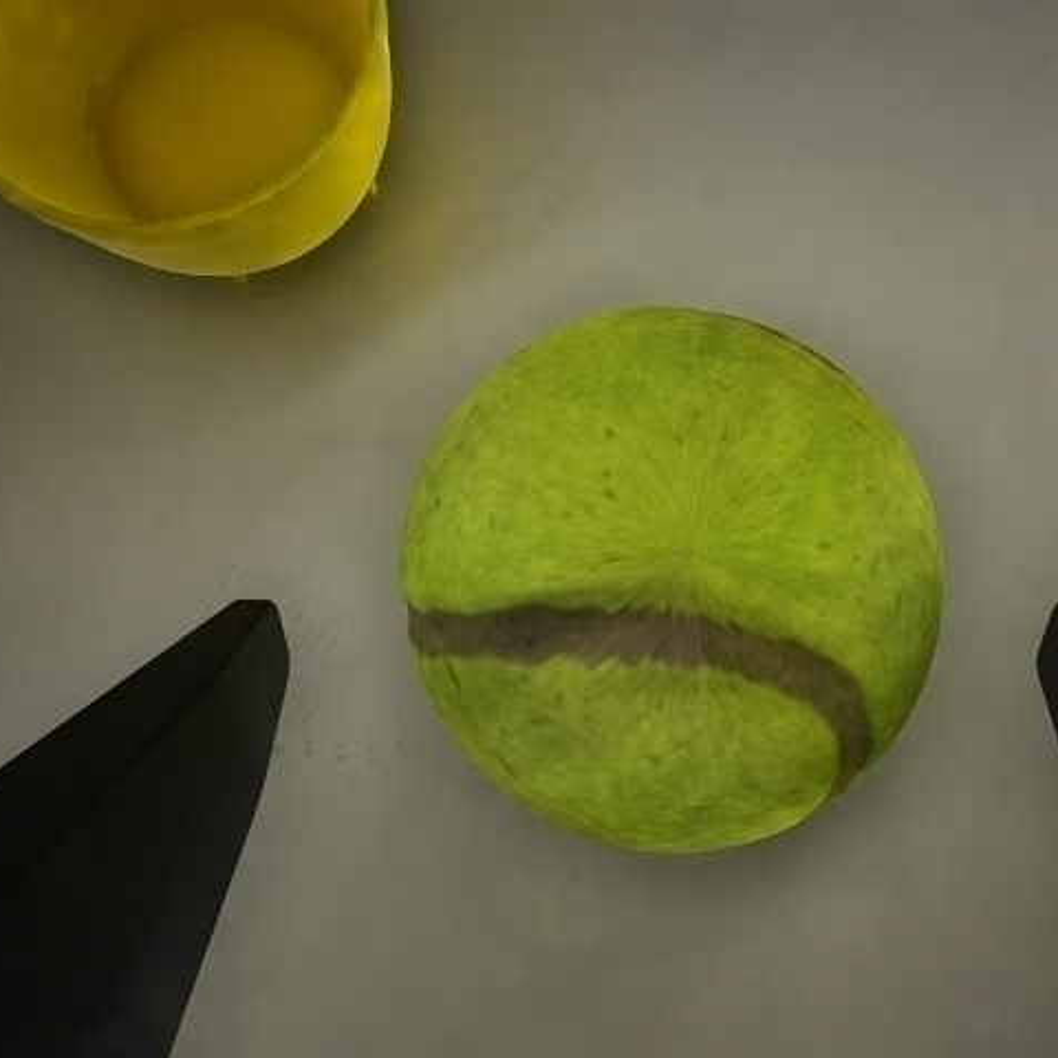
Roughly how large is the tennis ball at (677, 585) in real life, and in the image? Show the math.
Actual size ≈ 5.6 cm
Endpoints: (477, 385), (865, 773)
Size in the image = √((865 − 477)² + (773 − 385)²) = 549 px
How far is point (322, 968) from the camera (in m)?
0.14
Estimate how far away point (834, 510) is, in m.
0.08
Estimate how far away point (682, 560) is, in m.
0.08
